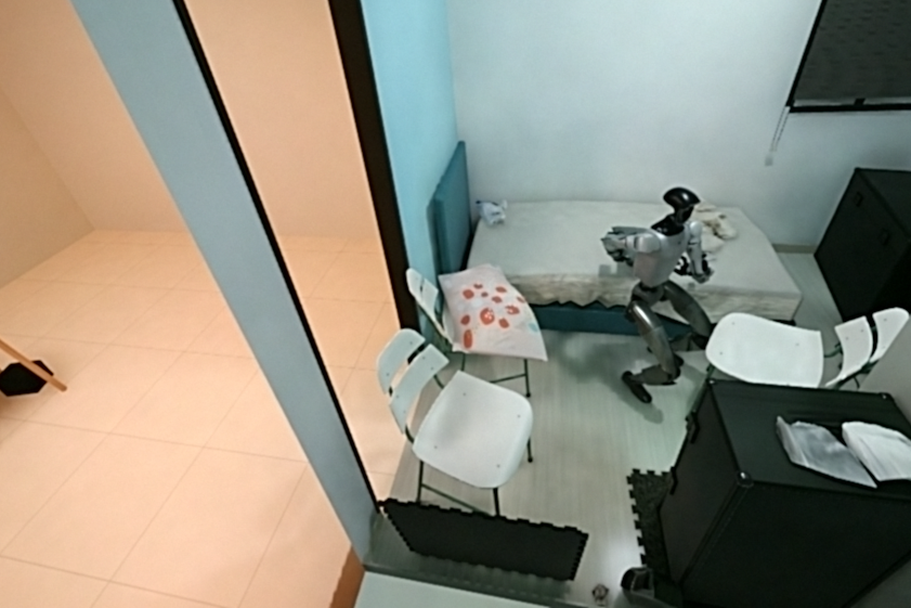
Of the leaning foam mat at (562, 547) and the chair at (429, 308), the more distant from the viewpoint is the chair.
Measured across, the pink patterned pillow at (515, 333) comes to 1.3 ft.
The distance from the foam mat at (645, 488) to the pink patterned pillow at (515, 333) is 2.9 ft.
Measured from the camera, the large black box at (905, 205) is 7.7 ft away.
